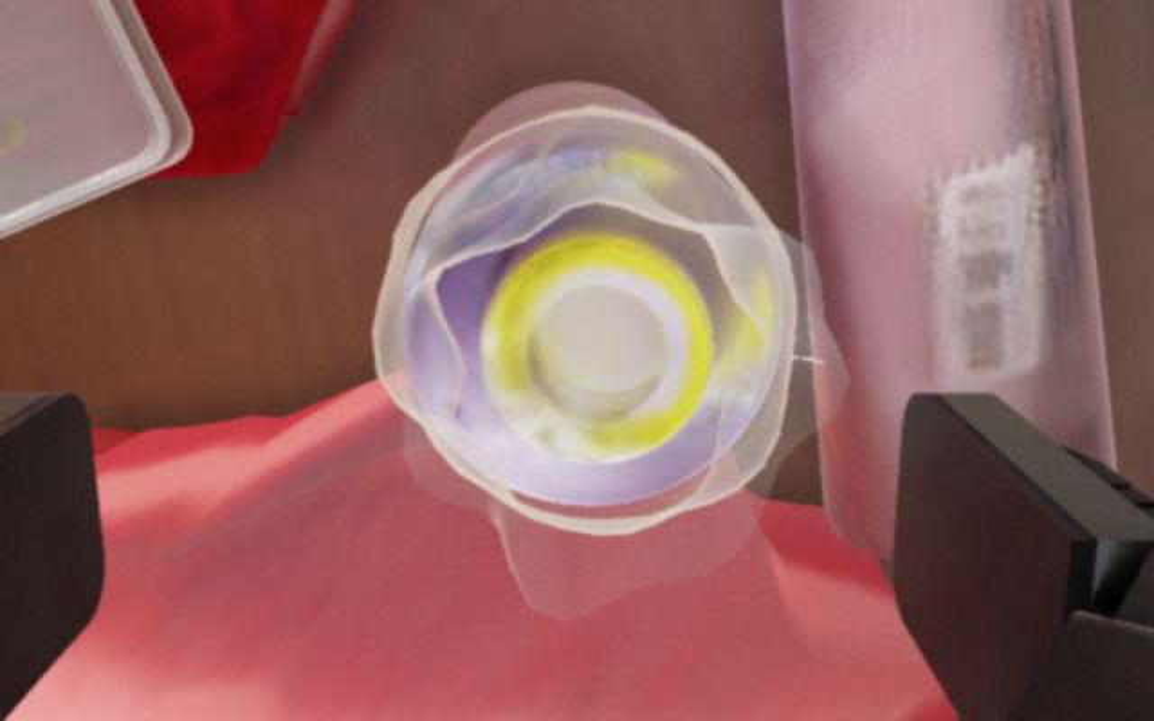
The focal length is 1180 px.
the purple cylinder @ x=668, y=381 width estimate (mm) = 53
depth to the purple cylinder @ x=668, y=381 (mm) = 132
